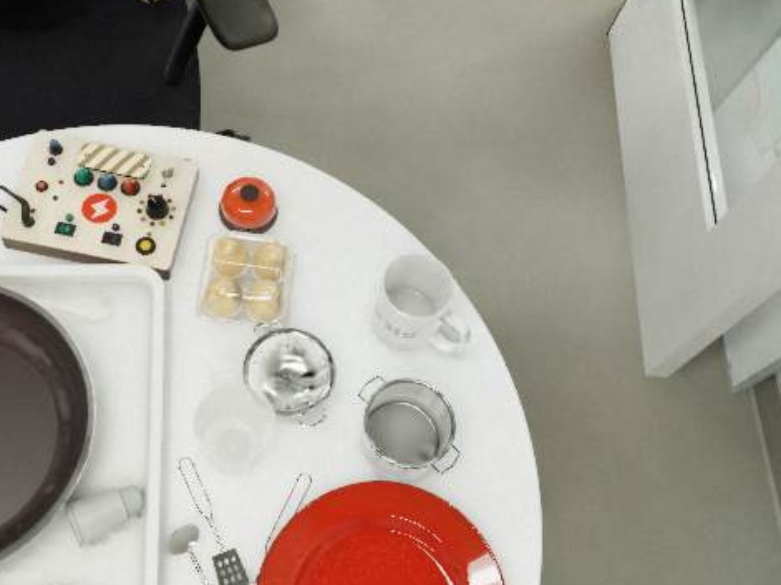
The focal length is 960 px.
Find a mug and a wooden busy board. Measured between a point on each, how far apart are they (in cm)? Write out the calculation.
Mug: pixel (410, 290), depth ~ 113.8 cm
Wooden busy board: pixel (68, 193), depth ~ 111.2 cm
Offset across the image ~ 41.4 cm
Depth offset = 113.8 - 111.2 = 2.6 cm
Straight-line distance = sqrt(offset across the image**2 + depth offset**2) = sqrt(41.4**2 + 2.6**2) = 41.5 cm
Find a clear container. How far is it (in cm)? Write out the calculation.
Location: (234, 431)
Edges: (223, 473), (243, 384)
Span in the image = sqrt((243 - 223)**2 + (473 - 384)**2) = 91 px
Real span ~ 9.4 cm
Distance = focal length * real span / span in the image = 960 * 9.4 / 91 = 99.2 cm
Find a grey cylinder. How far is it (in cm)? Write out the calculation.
Location: (111, 504)
Edges: (71, 527), (142, 498)
Span in the image = sqrt((142 - 71)**2 + (527 - 498)**2) = 77 px
Real span ~ 7.2 cm
Distance = focal length * real span / span in the image = 960 * 7.2 / 77 = 89.8 cm
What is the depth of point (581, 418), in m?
1.892
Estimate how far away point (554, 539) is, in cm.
177.6
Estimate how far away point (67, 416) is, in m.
1.011
